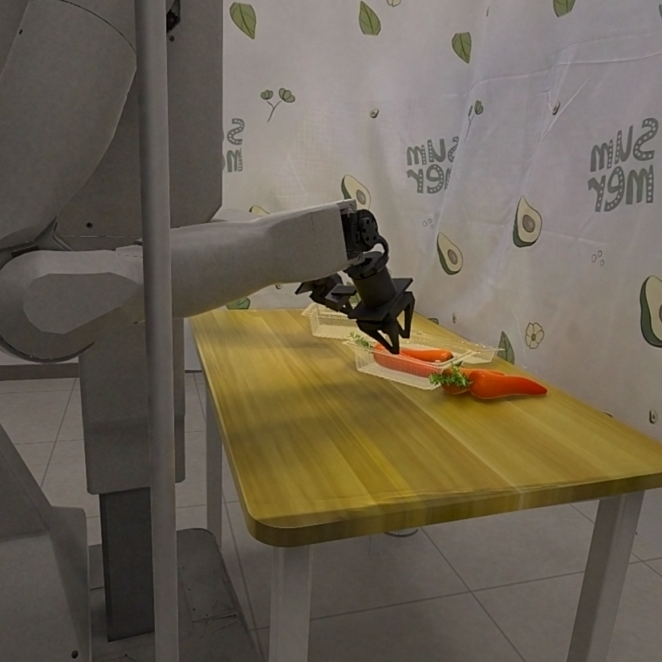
I need the actual distance from the spot at [63, 567] to the spot at [96, 556], not the on-screen one. (Unit: cm)
34.3
Which object lies further away from the lens, the red-orange carrot located at [493, 389] or the spot at [485, 627]?
spot at [485, 627]
Which sits in front relative to the camera, the spot at [310, 426] or the spot at [481, 530]?
spot at [310, 426]
Work out whether the spot at [96, 556] or the spot at [63, 567] is the more distant one.
spot at [96, 556]
Depth to the spot at [486, 456], please. (Unit: cm)
75.7
The spot at [241, 395] is how far from the camera in cm?
91.8
How much distance lies between the spot at [310, 426] and the spot at [486, 456], point to point in cm?
24.1
